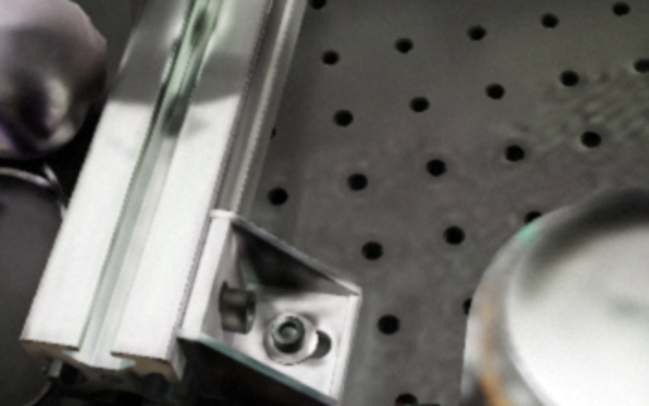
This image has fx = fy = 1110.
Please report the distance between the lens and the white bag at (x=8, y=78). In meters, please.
0.349 m.
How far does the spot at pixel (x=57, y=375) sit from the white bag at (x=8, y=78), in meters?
0.098 m.
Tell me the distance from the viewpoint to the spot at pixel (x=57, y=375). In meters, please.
0.306 m.
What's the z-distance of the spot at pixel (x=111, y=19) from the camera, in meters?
0.410 m.
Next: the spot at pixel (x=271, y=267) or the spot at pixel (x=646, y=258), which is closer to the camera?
The spot at pixel (x=646, y=258).
